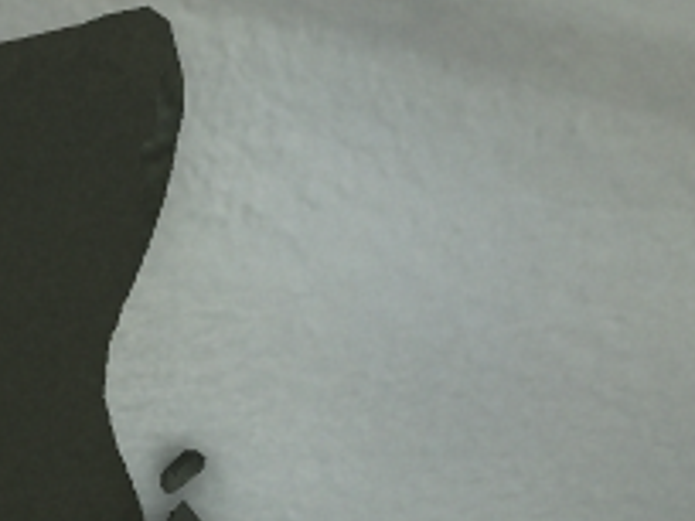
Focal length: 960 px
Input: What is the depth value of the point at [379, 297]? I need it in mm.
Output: 289
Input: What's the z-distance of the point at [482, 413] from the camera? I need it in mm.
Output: 311
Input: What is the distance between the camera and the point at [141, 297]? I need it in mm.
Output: 281
